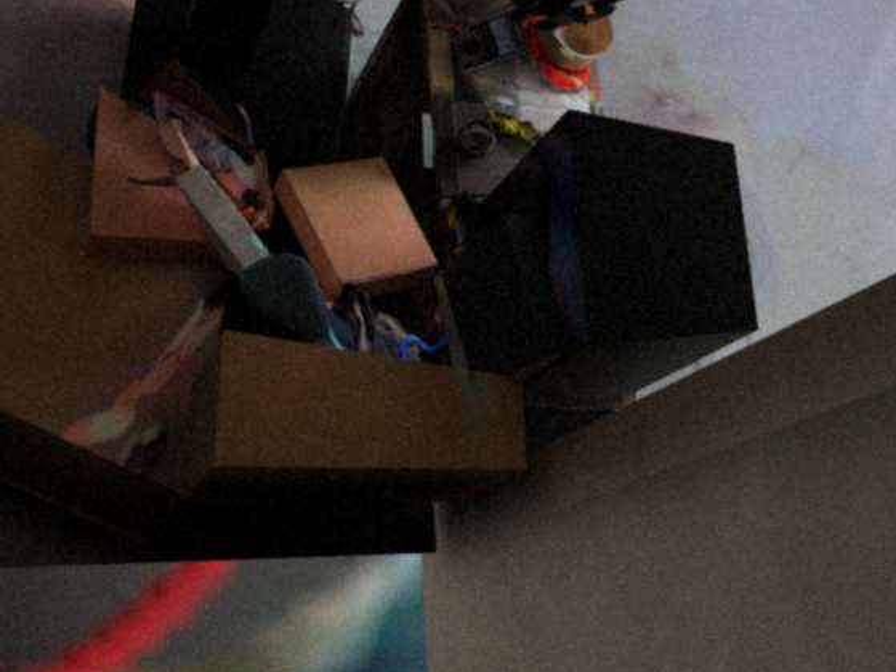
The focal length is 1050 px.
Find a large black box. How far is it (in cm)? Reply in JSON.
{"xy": [638, 324], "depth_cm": 204.9}
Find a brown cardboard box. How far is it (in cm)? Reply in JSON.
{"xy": [361, 207], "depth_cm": 240.7}
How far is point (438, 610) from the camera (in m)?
3.139
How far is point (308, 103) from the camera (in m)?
3.064
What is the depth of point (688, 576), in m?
1.979
